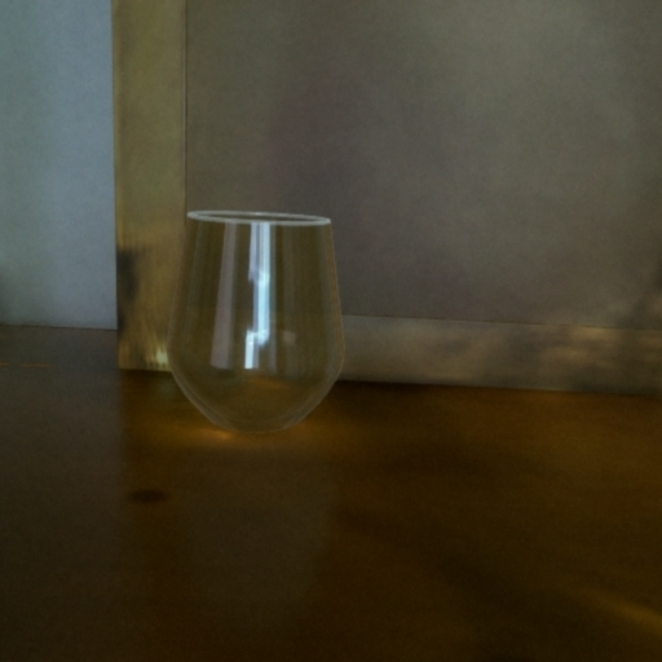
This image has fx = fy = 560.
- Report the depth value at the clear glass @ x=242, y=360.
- 25.4 centimeters.
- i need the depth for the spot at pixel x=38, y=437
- 27.1 centimeters.
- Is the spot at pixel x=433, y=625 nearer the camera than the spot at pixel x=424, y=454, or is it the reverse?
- The spot at pixel x=433, y=625.
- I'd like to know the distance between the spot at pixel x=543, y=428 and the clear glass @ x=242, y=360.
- 17.5 centimeters.
